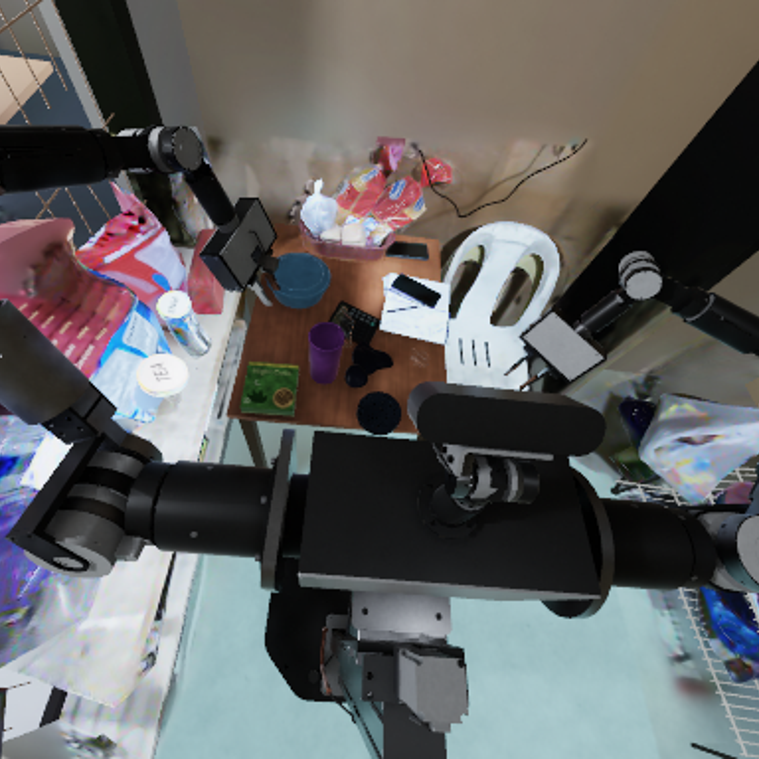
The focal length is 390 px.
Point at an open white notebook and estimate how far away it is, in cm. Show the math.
Pixel: (404, 323)
Edge pixels: (385, 303), (450, 314)
Apparent span = √((450 - 385)² + (314 - 303)²) = 66 px
Physical span ≈ 21.0 cm
Distance = focal length × physical span / apparent span = 390 × 21.0 / 66 = 124.1 cm
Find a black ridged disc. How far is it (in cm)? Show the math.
Pixel: (384, 408)
Edge pixels: (357, 412), (400, 412)
Apparent span = 400 - 357 = 43 px
Physical span ≈ 11.4 cm
Distance = focal length × physical span / apparent span = 390 × 11.4 / 43 = 103.4 cm
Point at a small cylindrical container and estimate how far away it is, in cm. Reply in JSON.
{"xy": [198, 338], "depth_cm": 77.4}
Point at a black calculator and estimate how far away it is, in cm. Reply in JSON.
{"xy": [362, 333], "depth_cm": 115.7}
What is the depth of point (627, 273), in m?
0.701
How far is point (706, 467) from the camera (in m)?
1.293
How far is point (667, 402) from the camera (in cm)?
148.3
